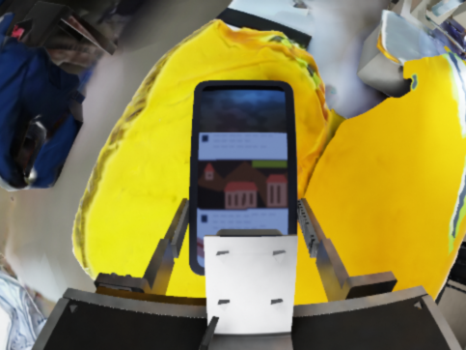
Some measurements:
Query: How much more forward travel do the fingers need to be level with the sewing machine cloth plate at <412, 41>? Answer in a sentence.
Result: Along where the gripper points, the separation between its tips and the sewing machine cloth plate at <412, 41> is 15.5 centimetres.
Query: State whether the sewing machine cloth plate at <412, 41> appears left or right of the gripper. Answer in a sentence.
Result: The sewing machine cloth plate at <412, 41> lies to the gripper's right.
